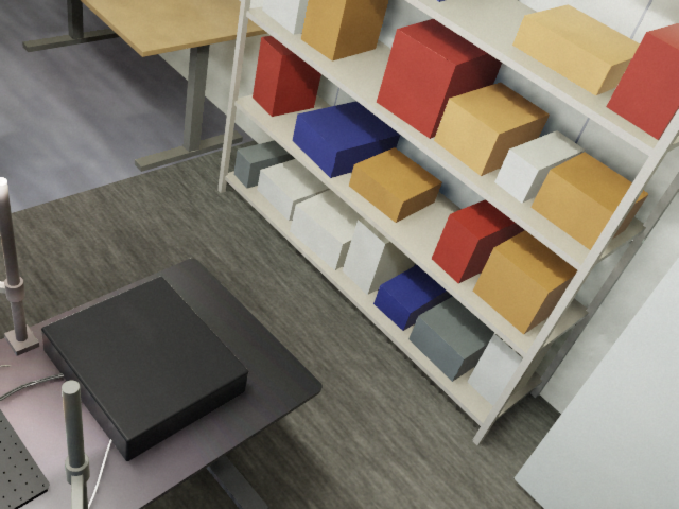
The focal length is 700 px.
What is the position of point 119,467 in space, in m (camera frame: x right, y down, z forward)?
(-0.509, 0.492, 1.617)

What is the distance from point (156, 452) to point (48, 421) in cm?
26.7

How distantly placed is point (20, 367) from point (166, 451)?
43.5 centimetres

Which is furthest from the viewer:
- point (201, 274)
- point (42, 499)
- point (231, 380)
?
point (201, 274)

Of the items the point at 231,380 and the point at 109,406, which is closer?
the point at 109,406

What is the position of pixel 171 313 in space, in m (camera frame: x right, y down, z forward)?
(-0.447, 0.157, 1.859)

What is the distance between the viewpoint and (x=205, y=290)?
207.1 cm

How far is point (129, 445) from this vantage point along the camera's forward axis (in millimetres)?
1585

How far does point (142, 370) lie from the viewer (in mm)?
1710

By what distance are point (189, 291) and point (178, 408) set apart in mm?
481

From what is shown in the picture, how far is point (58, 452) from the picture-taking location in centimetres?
161.2

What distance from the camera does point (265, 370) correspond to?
190.5 centimetres

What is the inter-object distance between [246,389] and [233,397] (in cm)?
4.9

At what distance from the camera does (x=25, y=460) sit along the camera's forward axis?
1.572 m

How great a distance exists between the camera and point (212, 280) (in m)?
2.106

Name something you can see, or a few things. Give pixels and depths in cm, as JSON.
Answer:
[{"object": "black box", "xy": [143, 353], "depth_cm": 174.7}]

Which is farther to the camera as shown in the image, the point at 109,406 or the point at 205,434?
the point at 205,434

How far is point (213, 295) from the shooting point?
6.769 feet
